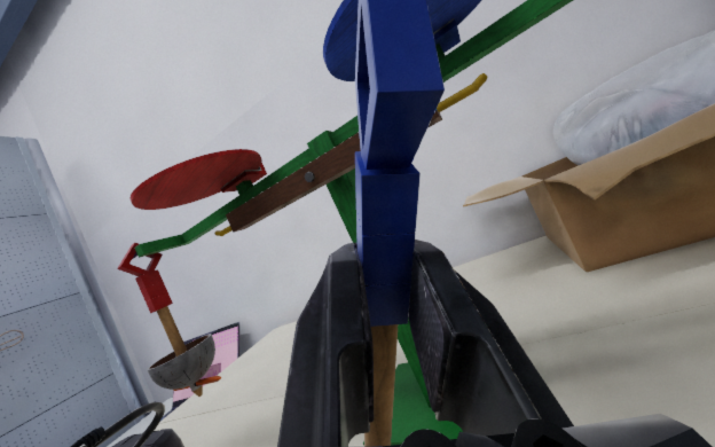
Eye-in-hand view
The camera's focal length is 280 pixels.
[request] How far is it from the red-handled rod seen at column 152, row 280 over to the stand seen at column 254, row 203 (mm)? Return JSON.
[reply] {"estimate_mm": 214}
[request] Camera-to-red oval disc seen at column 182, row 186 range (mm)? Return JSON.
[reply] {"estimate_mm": 280}
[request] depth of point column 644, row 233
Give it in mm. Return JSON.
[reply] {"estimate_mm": 395}
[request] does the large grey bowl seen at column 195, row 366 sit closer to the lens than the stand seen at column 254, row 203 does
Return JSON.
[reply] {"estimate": false}
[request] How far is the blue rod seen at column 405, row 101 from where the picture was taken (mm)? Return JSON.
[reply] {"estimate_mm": 46}
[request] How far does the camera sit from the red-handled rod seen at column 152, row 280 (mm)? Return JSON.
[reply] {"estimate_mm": 371}
